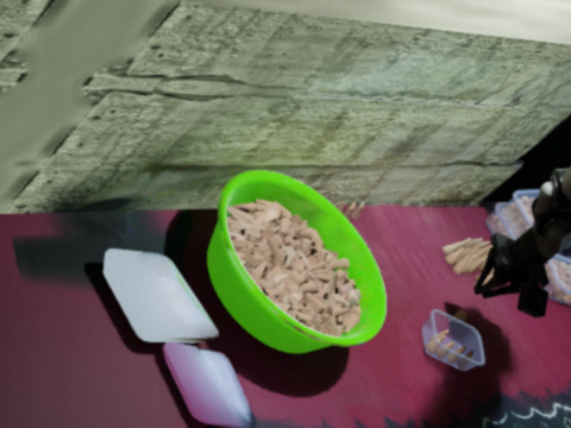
Say which is nearer to the lens: the filled clear container near x=519, y=221 or the white slab near x=165, y=316. Reply in plain English. Of the filled clear container near x=519, y=221 and the white slab near x=165, y=316, the lower depth value goes to the white slab.
Say which is nearer to the lens: the lid near x=208, y=391 or the spot at x=551, y=269. Reply in plain English. Of the lid near x=208, y=391 and the spot at x=551, y=269, the lower depth value goes to the lid near x=208, y=391.
Is the gap between the camera and the green plastic basin near x=363, y=263 smaller than 3.3 feet? (yes/no) no
I'd like the distance from the camera to the spot at x=370, y=259. Reply in plain English. The photo places the spot at x=370, y=259 at a depth of 7.4 feet.
